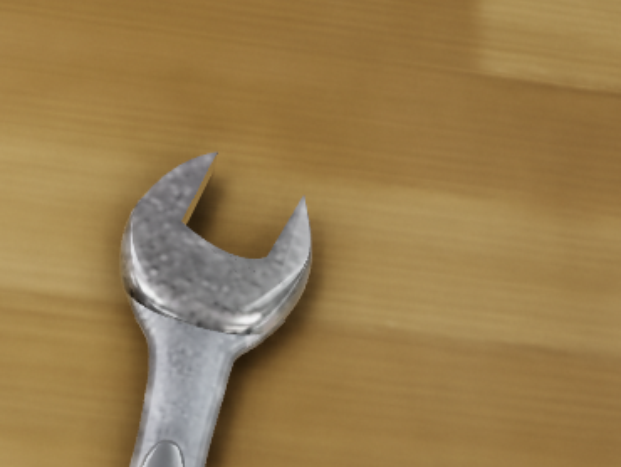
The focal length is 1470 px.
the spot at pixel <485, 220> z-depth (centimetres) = 25
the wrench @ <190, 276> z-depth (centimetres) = 23
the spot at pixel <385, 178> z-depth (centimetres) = 25
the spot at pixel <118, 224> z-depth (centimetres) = 24
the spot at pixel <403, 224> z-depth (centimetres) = 25
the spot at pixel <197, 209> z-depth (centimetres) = 24
